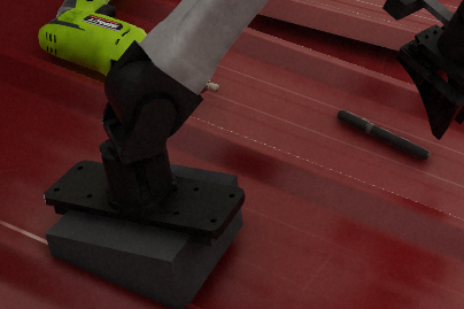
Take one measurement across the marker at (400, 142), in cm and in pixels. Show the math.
True span ≈ 9.4 cm
Opposite edges: (366, 126), (428, 155)
Span in pixels = sqrt((428 - 366)^2 + (155 - 126)^2) = 68 px
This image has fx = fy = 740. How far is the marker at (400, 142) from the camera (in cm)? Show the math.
Distance = focal length * true span / span in pixels = 740 * 9.4 / 68 = 102.3 cm
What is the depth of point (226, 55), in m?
1.143
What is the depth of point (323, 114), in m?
1.058
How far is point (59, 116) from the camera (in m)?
0.944
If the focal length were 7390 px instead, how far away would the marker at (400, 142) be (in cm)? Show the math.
Distance = focal length * true span / span in pixels = 7390 * 9.4 / 68 = 1021.6 cm
